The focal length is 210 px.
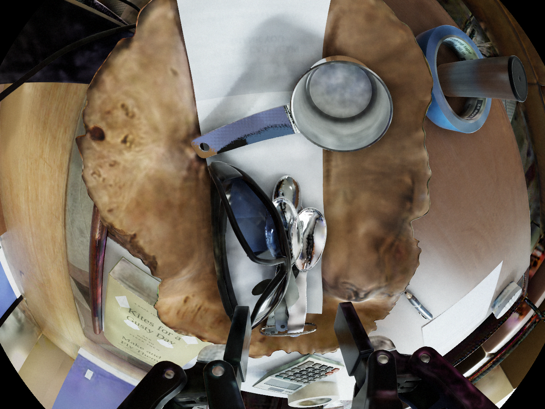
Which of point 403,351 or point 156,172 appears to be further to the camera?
point 403,351

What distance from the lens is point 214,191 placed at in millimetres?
136

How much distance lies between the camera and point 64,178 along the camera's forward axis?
56.3 cm

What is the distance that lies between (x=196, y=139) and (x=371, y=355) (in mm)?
148

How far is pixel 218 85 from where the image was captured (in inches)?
4.25

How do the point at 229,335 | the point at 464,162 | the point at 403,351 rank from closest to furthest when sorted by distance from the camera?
the point at 229,335 < the point at 464,162 < the point at 403,351

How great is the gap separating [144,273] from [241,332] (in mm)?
173

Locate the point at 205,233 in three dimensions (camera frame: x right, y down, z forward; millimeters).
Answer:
(-50, 22, 151)

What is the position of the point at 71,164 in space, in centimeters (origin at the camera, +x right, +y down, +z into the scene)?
(-76.0, -15.1, 52.9)

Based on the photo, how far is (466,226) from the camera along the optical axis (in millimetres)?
183

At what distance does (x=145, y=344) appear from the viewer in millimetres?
214

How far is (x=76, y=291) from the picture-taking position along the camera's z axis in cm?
81.5

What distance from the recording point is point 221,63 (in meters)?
0.099

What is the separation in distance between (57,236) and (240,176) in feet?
4.099

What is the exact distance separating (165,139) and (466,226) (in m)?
0.323

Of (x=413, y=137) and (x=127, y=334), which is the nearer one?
(x=413, y=137)

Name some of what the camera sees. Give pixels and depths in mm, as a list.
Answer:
- small grey cylinder (455, 82): 101 mm
- paper sheet (453, 322): 281 mm
- long black cable (117, 30): 147 mm

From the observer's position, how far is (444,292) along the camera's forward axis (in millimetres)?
231
